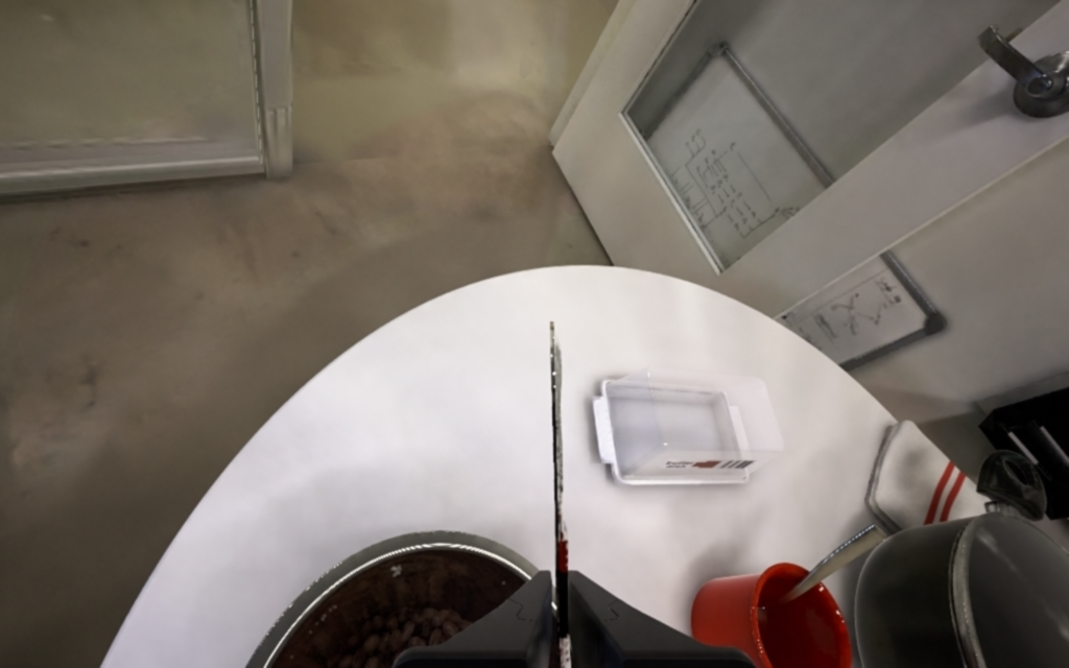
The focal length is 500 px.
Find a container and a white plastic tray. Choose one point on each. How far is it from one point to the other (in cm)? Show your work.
Container: at (736, 438), depth ~ 43.1 cm
White plastic tray: at (610, 449), depth ~ 44.7 cm
Gap across the image ~ 10.7 cm
Depth gap = 44.7 - 43.1 = 1.6 cm
Total distance = sqrt(gap across the image**2 + depth gap**2) = sqrt(10.7**2 + 1.6**2) = 10.8 cm
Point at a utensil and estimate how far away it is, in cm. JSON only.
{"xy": [865, 538], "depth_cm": 37.1}
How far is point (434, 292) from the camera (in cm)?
134.6
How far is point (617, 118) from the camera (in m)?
1.511
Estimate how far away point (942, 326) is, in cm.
111.3
